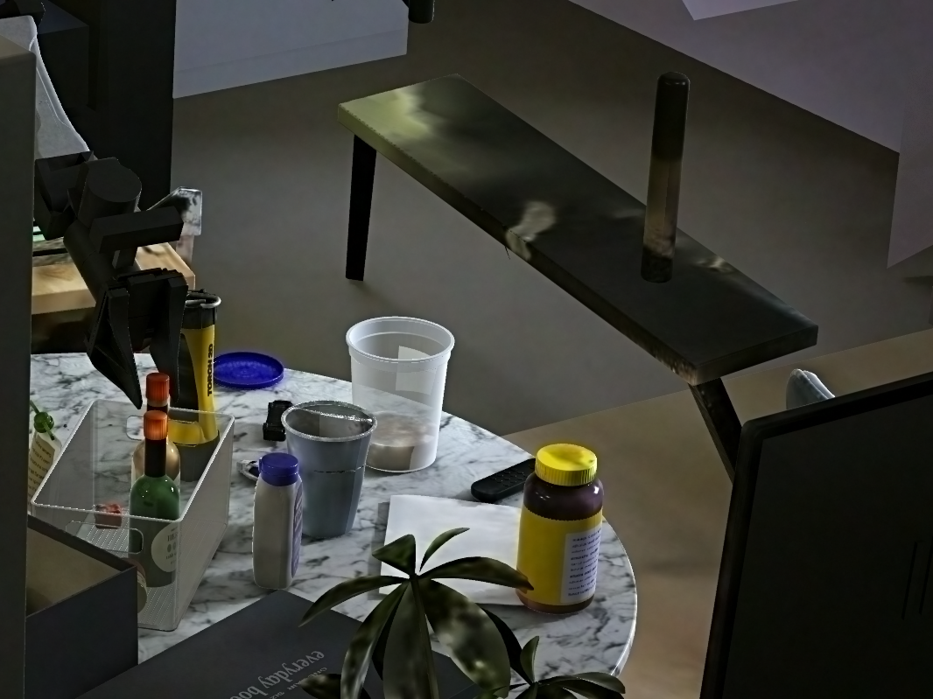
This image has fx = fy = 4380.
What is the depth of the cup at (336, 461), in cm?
454.6
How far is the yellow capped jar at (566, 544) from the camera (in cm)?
438.0
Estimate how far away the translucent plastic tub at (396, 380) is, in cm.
477.3
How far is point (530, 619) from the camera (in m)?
4.379
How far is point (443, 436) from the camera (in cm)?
476.0
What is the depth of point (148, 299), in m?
4.430
